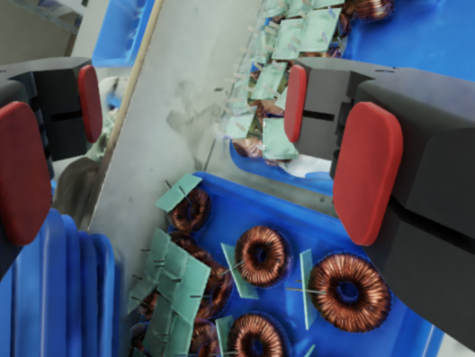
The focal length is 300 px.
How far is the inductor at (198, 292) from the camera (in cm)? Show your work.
Physical span ~ 5.7 cm
Edges: (180, 316), (221, 264)
Span in pixels = sqrt((221 - 180)**2 + (316 - 264)**2) = 66 px
Distance = focal length * physical span / span in pixels = 300 * 5.7 / 66 = 25.9 cm
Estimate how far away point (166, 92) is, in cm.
30.7
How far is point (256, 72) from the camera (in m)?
0.281
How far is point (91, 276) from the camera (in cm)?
19.1
